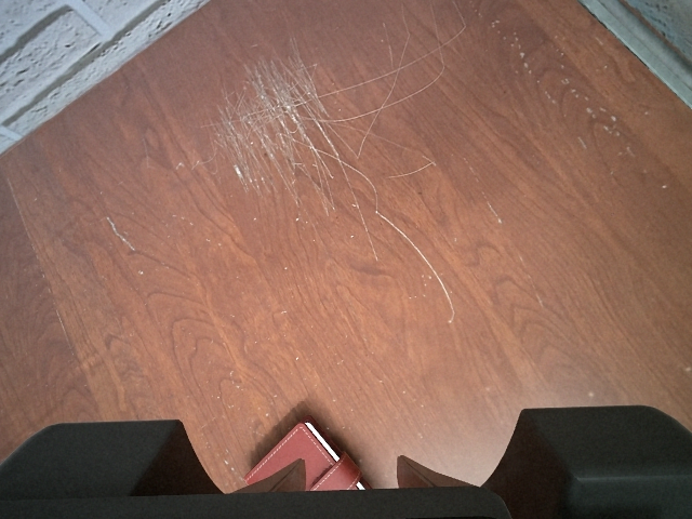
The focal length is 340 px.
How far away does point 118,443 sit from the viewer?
4.2cm

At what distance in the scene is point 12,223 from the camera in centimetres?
38.6

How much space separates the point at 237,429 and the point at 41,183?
354 mm

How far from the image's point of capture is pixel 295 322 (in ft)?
1.010

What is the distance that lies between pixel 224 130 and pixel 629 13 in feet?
1.355

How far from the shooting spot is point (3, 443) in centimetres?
34.7

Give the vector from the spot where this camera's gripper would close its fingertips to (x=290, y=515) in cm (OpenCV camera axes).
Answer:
(-0.8, -6.2, -10.9)

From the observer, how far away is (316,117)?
33.3 cm

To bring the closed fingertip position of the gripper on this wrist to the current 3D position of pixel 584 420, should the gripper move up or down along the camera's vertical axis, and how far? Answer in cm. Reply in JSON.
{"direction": "up", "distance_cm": 6.5}

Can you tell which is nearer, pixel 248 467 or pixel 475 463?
pixel 475 463

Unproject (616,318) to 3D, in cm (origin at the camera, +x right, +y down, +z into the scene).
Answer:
(20.8, 4.5, 26.1)

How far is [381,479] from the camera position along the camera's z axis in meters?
0.276

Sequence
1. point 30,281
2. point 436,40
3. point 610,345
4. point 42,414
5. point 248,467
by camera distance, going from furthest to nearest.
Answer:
point 30,281, point 42,414, point 436,40, point 248,467, point 610,345

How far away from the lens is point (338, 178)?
320 mm

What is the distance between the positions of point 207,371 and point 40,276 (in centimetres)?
22.5

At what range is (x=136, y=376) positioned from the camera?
1.082 ft

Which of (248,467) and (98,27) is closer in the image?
(248,467)

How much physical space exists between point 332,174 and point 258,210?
0.079 m

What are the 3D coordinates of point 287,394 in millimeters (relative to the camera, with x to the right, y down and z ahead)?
(-52, 119, 300)

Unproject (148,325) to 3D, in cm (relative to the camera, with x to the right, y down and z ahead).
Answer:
(-19.5, 6.6, 33.5)

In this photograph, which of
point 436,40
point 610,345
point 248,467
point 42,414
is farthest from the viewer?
point 42,414

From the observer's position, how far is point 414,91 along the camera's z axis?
31.8 cm

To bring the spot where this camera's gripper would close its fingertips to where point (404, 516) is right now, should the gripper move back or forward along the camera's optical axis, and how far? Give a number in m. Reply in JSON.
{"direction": "back", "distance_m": 0.109}

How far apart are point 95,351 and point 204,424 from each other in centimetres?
14.0

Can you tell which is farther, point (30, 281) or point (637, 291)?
point (30, 281)

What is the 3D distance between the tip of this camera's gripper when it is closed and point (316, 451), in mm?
144

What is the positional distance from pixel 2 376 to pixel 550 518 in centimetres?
50.9
